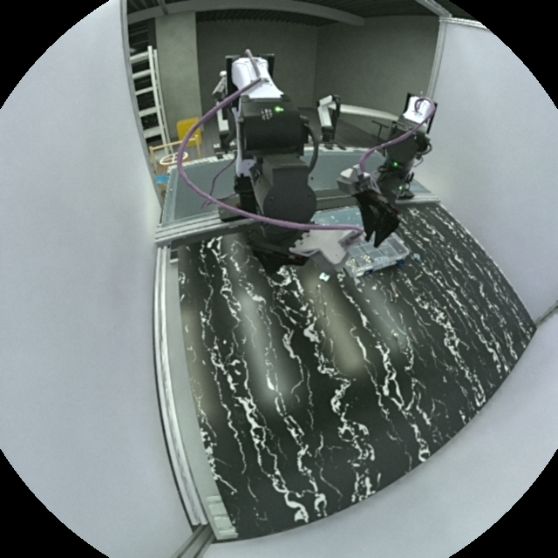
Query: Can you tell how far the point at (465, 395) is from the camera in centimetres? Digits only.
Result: 34.2
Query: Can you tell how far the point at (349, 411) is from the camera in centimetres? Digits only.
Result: 35.0
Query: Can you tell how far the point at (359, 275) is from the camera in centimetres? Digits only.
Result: 54.7
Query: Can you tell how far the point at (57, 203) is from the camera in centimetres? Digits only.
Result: 18.9
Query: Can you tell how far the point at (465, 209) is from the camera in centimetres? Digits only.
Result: 75.2
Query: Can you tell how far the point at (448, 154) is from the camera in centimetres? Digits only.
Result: 73.4
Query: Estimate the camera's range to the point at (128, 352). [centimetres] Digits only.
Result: 33.8
